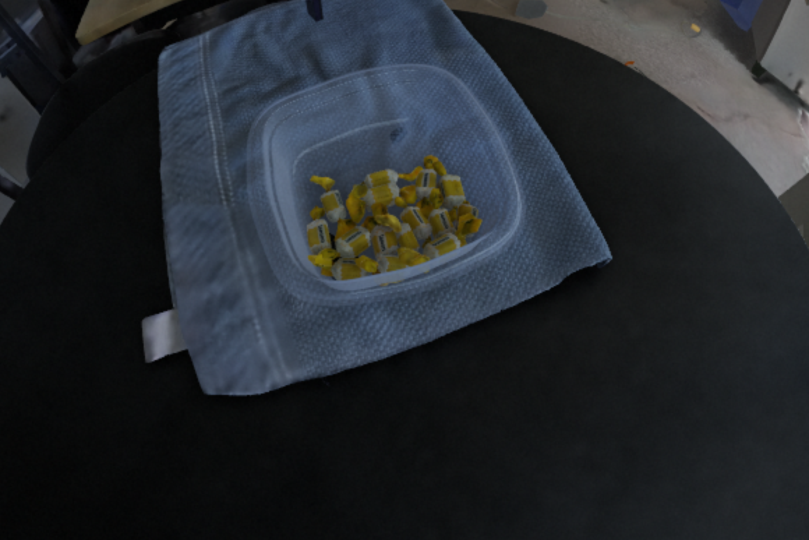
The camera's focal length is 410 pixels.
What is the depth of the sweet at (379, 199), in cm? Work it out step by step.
Physical span ≈ 5.3 cm
Endpoints: (348, 210), (415, 187)
Span in the image = √((415 - 348)² + (210 - 187)²) = 71 px
Distance from the camera = focal length × physical span / span in the image = 410 × 5.3 / 71 = 30.6 cm
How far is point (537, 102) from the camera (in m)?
0.366
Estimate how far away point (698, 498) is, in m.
0.235
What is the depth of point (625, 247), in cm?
31.2
